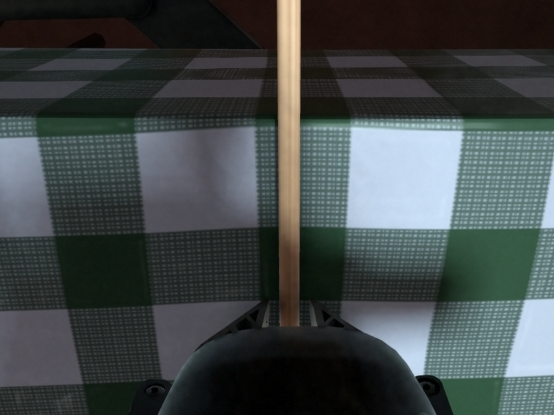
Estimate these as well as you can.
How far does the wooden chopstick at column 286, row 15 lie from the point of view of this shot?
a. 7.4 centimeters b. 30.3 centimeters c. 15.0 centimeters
c
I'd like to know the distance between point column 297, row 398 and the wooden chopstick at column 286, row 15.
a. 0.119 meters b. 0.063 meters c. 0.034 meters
a
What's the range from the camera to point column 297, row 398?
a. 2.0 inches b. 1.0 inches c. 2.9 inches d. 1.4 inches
a
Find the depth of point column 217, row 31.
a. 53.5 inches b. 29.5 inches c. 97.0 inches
b
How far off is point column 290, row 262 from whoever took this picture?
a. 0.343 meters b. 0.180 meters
b
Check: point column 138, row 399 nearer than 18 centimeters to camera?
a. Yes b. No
a
